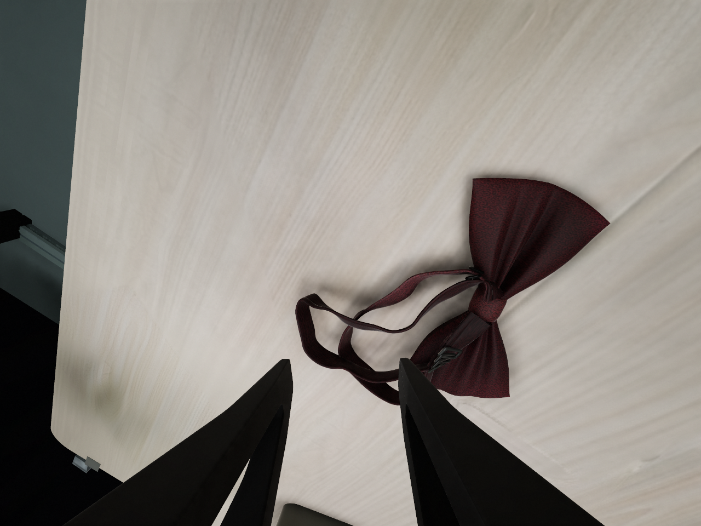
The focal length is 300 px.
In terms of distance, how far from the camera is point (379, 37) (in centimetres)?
12.2

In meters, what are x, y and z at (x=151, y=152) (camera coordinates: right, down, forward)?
(-0.113, -0.063, 0.168)

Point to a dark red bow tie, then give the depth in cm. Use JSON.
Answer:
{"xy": [522, 224], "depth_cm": 12.8}

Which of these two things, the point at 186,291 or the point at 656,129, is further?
the point at 186,291

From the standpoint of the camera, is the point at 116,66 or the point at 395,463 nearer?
the point at 116,66

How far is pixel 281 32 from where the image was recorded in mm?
129

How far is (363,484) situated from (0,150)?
1.61m

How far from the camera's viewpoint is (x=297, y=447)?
0.838 feet

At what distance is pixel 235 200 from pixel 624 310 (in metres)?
0.21

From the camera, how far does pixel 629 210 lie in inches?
4.98

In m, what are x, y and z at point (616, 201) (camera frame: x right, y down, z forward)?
(0.113, -0.026, 0.126)

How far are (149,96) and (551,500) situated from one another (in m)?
0.21

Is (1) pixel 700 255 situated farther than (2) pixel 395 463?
No

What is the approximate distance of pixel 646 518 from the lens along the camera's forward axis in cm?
19.7

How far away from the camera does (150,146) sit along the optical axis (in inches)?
6.57

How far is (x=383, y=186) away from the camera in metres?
0.15

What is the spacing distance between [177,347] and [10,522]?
1.09m

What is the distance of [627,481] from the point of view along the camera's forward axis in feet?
0.61
